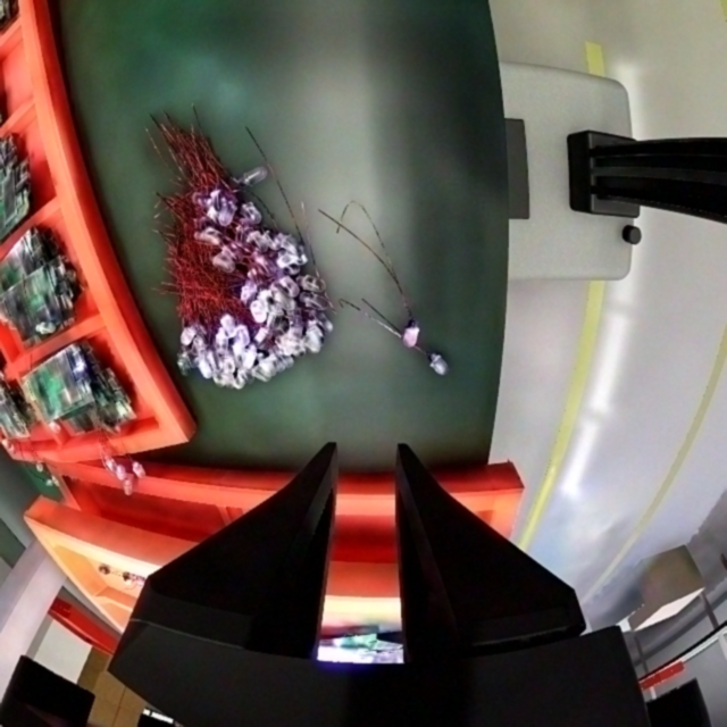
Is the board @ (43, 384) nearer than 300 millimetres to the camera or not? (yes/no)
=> yes
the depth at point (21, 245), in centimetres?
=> I'd estimate 13.7 centimetres.
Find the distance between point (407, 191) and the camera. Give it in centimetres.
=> It's 14.4 centimetres away.
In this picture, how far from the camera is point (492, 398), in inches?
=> It's 7.5 inches away.
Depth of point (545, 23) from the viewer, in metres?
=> It's about 0.513 metres away.
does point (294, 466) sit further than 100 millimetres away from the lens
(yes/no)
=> yes
